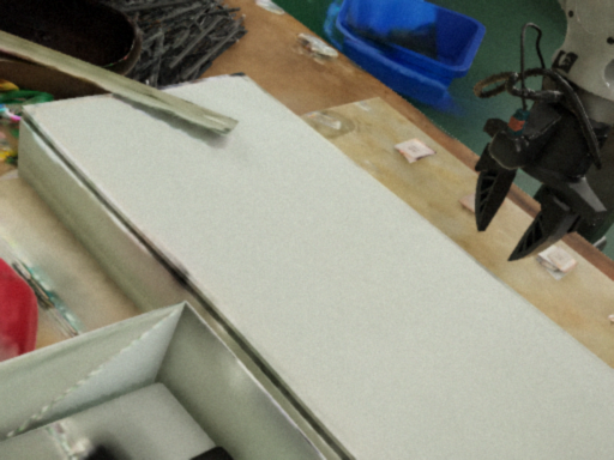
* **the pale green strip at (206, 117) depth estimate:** 75 cm
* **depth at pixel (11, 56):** 81 cm
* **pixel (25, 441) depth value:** 46 cm
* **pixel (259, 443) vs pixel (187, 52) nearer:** Pixel (259, 443)
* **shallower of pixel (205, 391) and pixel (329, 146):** Pixel (205, 391)
